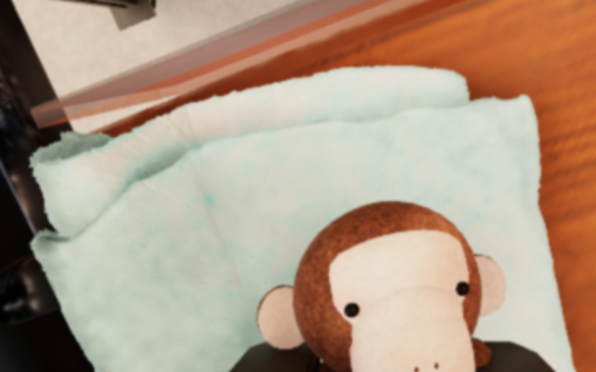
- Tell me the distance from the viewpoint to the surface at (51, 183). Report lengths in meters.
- 0.127 meters
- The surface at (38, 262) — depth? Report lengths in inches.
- 5.4 inches
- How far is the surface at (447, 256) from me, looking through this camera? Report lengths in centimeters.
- 10.3 centimeters
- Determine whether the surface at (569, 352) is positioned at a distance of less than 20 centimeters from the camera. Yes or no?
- yes
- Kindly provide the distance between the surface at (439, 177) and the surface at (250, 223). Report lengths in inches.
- 1.8 inches
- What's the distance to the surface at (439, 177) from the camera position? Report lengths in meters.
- 0.147 meters
